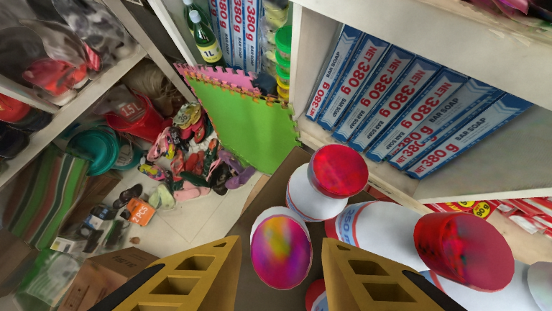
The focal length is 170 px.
> Can you tell me the distance from the gripper's fingers to the surface at (309, 34), in meters?
Approx. 0.435 meters
> Which way is the surface at (389, 19) from the hand, and how far along each of the hand's axes, in meters?
Right: 0.136 meters; up: 0.165 meters; forward: 0.208 meters
> gripper has to go right for the surface at (310, 234)? Write 1 for yes and 0 for no.
1
